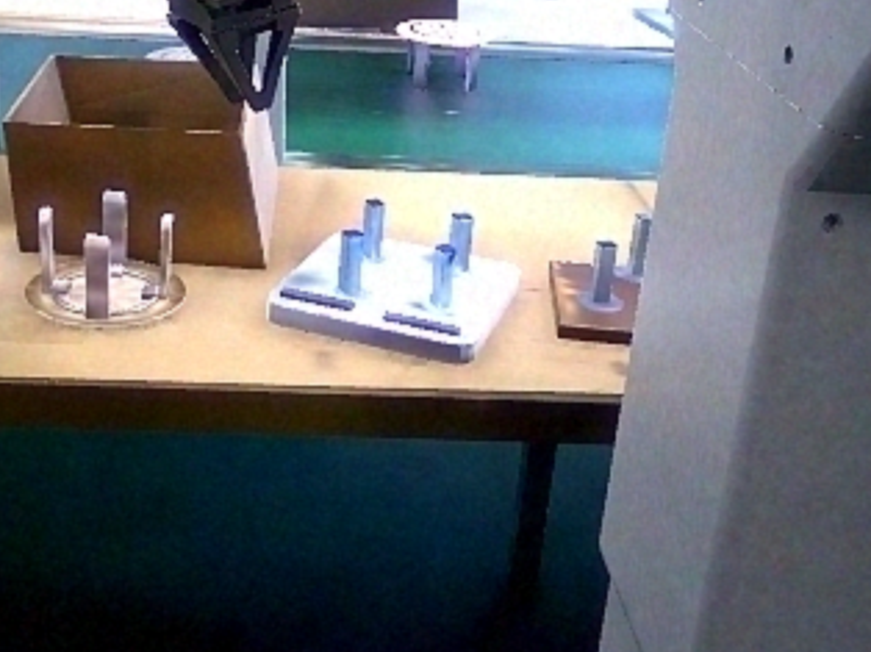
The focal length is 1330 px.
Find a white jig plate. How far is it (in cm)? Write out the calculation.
Pixel: (403, 287)
Edges: (310, 254), (509, 300)
Apparent size = √((509 - 310)² + (300 - 254)²) = 204 px
Real size ≈ 14.8 cm
Distance from the camera = focal length × real size / apparent size = 1330 × 14.8 / 204 = 96.5 cm
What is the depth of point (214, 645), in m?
1.758
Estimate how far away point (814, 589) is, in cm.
55.0
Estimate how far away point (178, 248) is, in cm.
96.8
